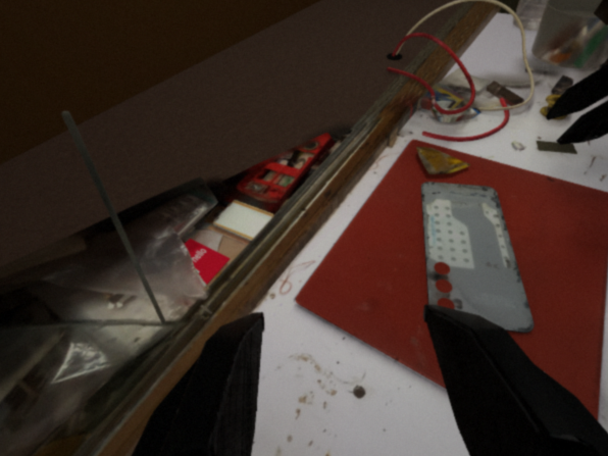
For this image, determine the depth of the red cable seen at [434, 136].
A. 66 cm
B. 42 cm
=> B.
Is the yellow packet seen at [442, 165] less than 50 cm from the camera?
A. Yes
B. No
=> A.
Quick one: depth of the red mat seen at [380, 291]?
A. 47 cm
B. 28 cm
=> B.
In this picture, how far from the camera is the spot at [546, 351]?
A. 12 cm
B. 24 cm
=> B.
What is the range offset of the spot at [524, 324] behind the spot at [473, 392]?
A. 18 cm
B. 10 cm
C. 5 cm
D. 3 cm
=> A.
If I'm looking through this camera, how far away is the spot at [520, 274]?
A. 15 cm
B. 101 cm
C. 28 cm
D. 53 cm
=> C.
Can you tell how far the grey phone back cover seen at [475, 224] is from the camera?
A. 62 cm
B. 32 cm
=> B.
What depth does the camera see the spot at [198, 367] at?
A. 11 cm
B. 7 cm
C. 19 cm
=> B.
